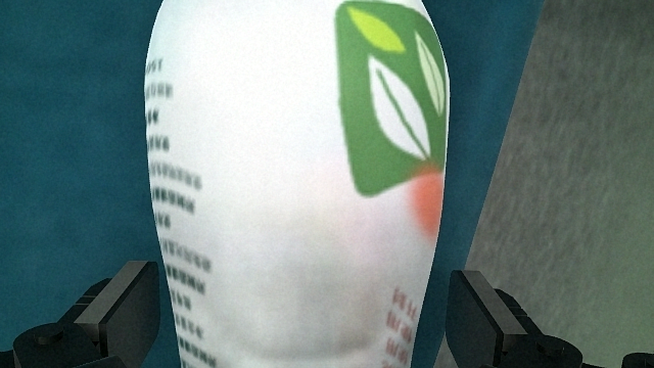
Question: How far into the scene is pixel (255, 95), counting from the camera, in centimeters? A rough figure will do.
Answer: about 9 centimeters

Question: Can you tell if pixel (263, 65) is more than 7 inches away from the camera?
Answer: no

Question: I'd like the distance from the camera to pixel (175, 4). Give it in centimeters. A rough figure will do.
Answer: about 10 centimeters

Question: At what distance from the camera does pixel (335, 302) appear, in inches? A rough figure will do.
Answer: about 4 inches

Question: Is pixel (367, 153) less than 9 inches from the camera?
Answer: yes

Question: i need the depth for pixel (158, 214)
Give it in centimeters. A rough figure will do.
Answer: about 11 centimeters

